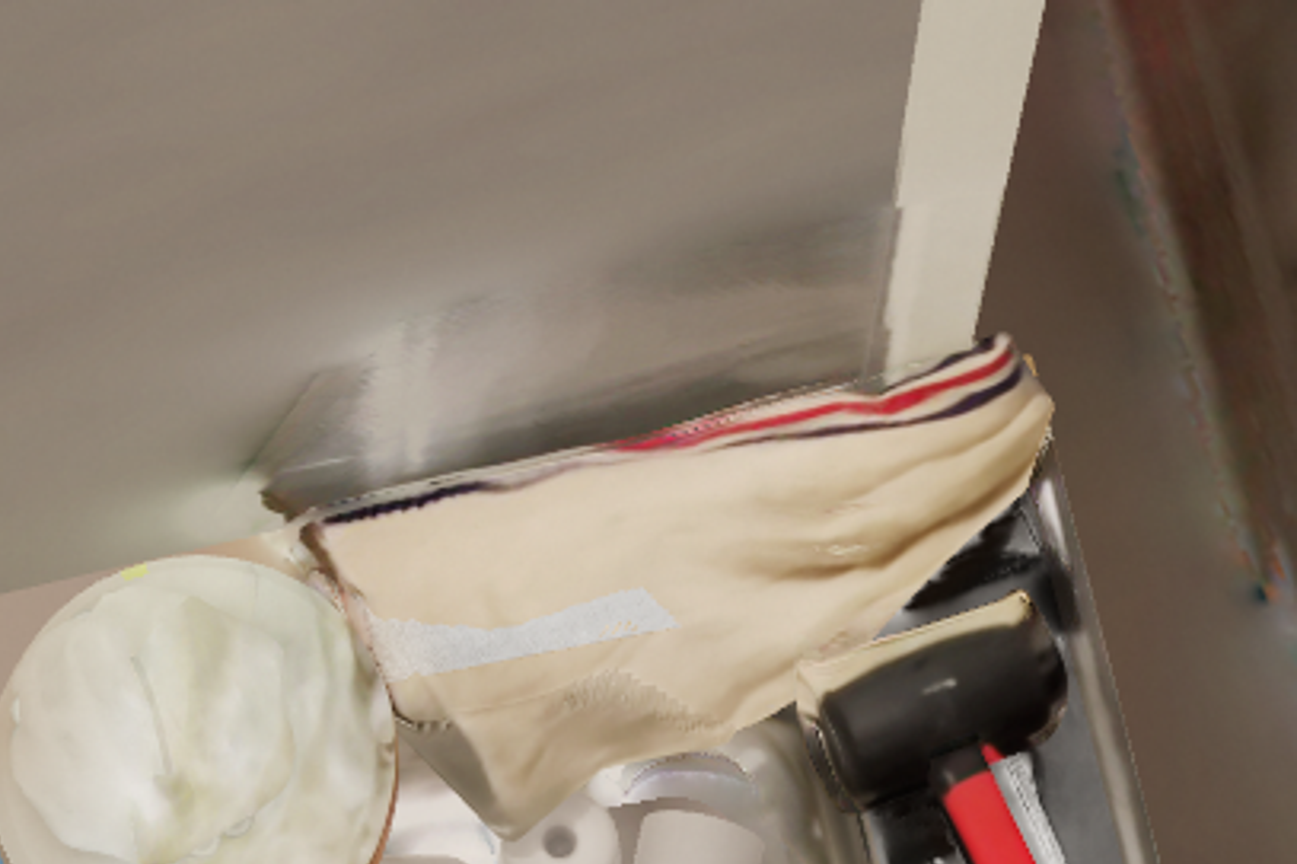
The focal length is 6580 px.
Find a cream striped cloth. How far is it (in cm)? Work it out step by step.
Pixel: (791, 492)
Edge pixels: (662, 437), (741, 729)
Span in pixels = √((741 − 662)² + (729 − 437)²) = 302 px
Physical span ≈ 14.7 cm
Depth = focal length × physical span / span in pixels = 6580 × 14.7 / 302 = 320.3 cm
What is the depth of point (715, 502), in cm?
317.8
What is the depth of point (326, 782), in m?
3.064
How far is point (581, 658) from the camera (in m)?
3.177
